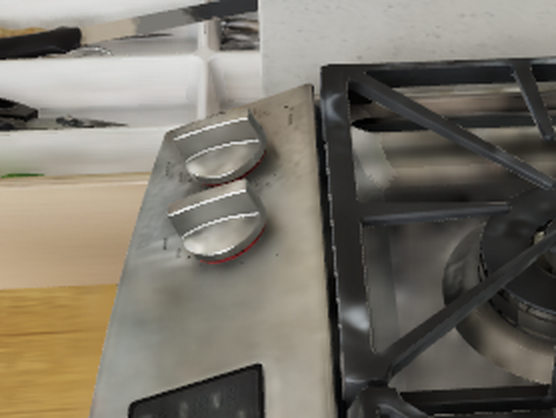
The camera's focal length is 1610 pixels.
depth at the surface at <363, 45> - 113.6 cm
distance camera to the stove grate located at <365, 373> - 84.9 cm
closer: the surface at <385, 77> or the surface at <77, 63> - The surface at <385, 77>
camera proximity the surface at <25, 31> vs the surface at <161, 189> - The surface at <161, 189>
